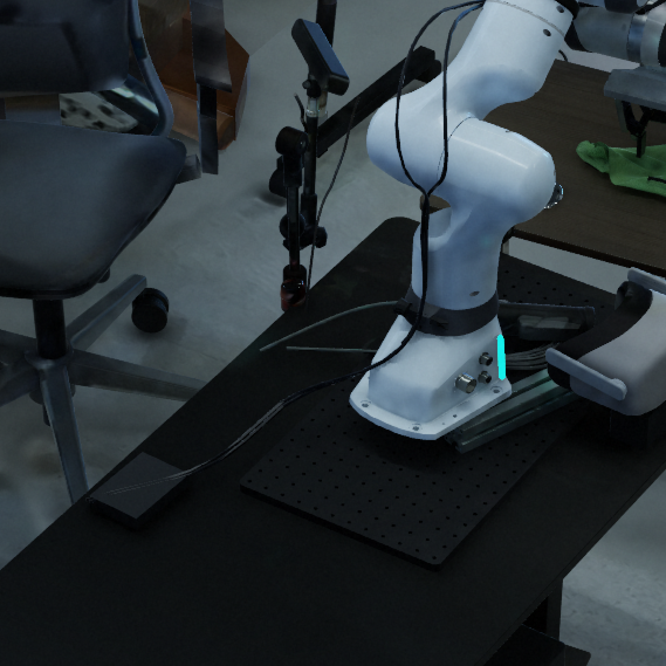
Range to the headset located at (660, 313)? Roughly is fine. Approximately 421 centimetres.
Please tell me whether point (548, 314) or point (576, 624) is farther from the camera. point (576, 624)
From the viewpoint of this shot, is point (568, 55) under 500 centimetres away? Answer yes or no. No.
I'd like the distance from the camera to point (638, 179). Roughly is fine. It's about 473 centimetres away.
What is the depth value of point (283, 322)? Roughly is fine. Maybe 445 centimetres.
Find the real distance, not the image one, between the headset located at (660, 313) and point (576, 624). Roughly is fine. Looks like 96 centimetres.
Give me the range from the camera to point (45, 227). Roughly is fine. About 500 centimetres.
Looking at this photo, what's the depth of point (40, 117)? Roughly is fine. 532 centimetres or so.
